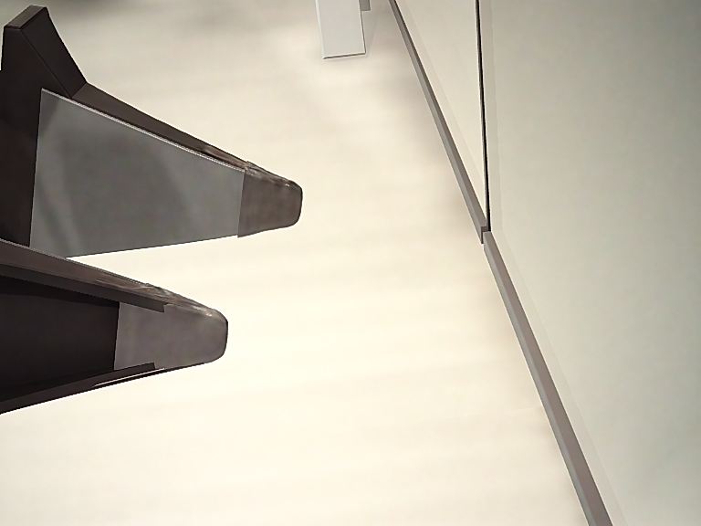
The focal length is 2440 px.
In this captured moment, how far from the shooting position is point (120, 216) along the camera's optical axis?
1.910 feet

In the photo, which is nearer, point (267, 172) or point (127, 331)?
point (127, 331)

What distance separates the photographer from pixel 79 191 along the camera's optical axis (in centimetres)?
58.4

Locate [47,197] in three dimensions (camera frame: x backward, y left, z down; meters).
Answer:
(-0.587, 0.073, -0.016)

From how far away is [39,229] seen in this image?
1.936ft

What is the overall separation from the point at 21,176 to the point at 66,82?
0.026 metres

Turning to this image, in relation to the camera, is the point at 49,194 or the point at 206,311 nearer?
the point at 206,311

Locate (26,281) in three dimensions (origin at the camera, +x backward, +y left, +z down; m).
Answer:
(-0.489, 0.065, 0.004)

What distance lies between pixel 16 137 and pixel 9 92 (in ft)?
0.036

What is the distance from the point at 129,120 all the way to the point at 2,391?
0.104m

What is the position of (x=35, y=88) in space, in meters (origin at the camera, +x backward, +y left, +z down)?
(-0.581, 0.075, -0.042)

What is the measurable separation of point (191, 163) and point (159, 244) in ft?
0.074

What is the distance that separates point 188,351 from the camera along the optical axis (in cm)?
49.0

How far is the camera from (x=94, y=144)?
57.9 cm

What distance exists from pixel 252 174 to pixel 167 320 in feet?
0.295

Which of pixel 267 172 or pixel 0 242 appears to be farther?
pixel 267 172

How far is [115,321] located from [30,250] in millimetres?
22

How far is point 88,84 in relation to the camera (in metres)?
0.592

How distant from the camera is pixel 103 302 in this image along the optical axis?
1.606ft

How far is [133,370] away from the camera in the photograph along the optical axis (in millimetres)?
490

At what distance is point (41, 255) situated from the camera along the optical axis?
19.20 inches
